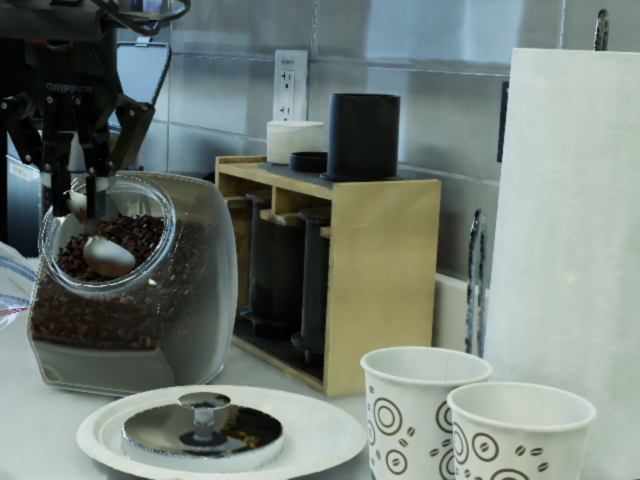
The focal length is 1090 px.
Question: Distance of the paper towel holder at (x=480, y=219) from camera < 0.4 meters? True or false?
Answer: False

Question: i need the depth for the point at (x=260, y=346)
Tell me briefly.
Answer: Roughly 1.143 meters.

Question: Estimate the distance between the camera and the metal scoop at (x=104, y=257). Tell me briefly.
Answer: 0.971 meters from the camera.

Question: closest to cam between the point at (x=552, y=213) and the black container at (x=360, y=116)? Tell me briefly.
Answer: Going with the point at (x=552, y=213).

